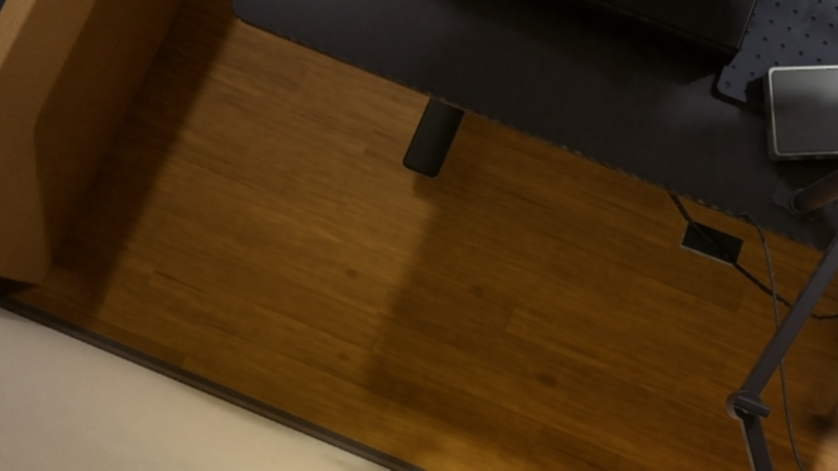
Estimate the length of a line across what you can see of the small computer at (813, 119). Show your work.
Actual span ≈ 12.0 cm
Endpoints: (811, 65), (815, 159)
Span in the image = sqrt((815 - 811)^2 + (159 - 65)^2) = 94 px
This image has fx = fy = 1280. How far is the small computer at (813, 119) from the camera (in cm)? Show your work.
Depth = focal length * actual span / span in the image = 1280 * 12.0 / 94 = 163.4 cm
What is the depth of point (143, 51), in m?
2.302
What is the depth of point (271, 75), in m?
2.380
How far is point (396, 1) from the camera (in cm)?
166.6
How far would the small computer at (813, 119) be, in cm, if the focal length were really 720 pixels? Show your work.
Depth = focal length * actual span / span in the image = 720 * 12.0 / 94 = 91.9 cm
